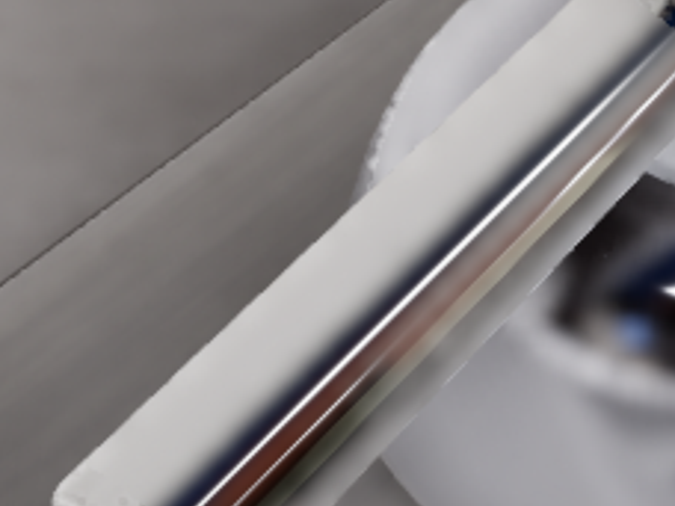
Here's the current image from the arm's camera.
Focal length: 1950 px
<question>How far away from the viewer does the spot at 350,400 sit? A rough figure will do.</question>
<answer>11 centimetres</answer>
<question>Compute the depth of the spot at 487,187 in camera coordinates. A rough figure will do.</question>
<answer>12 centimetres</answer>
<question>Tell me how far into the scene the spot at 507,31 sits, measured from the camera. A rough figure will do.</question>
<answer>15 centimetres</answer>
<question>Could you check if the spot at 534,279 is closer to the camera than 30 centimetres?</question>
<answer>Yes</answer>
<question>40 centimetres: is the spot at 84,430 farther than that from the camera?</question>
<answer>No</answer>
